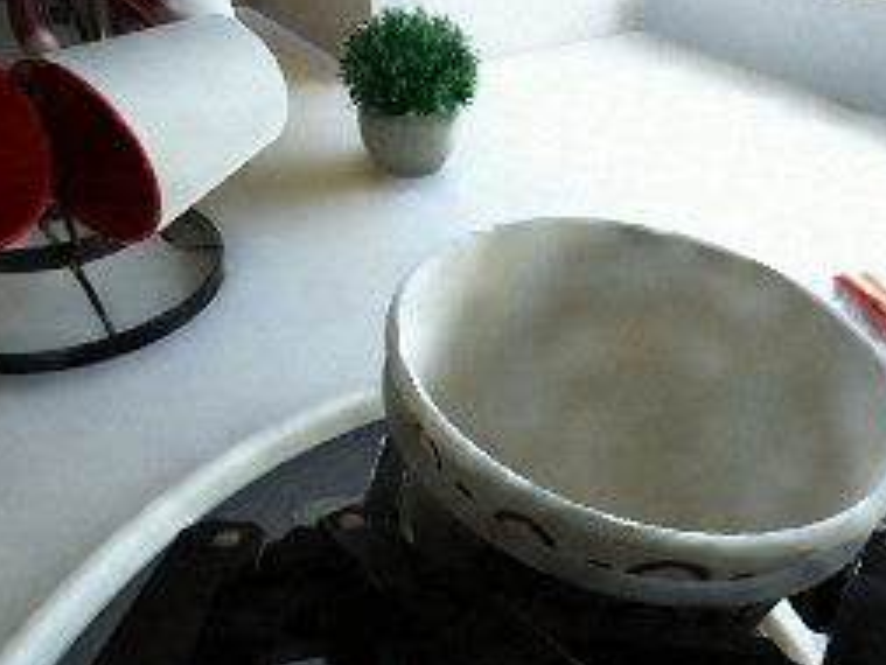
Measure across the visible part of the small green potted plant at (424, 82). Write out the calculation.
Actual span ≈ 10.7 cm
Edge pixels: (357, 117), (475, 57)
Span in the image = √((475 - 357)² + (117 - 57)²) = 132 px
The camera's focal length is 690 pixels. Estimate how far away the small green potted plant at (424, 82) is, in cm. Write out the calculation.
Distance from the camera = focal length · actual span / span in the image = 690 · 10.7 / 132 = 55.9 cm
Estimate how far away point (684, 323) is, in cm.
15.4
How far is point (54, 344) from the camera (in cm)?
41.0
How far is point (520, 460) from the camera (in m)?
0.181
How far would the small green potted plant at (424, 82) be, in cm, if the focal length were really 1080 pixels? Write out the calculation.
Distance from the camera = focal length · actual span / span in the image = 1080 · 10.7 / 132 = 87.5 cm
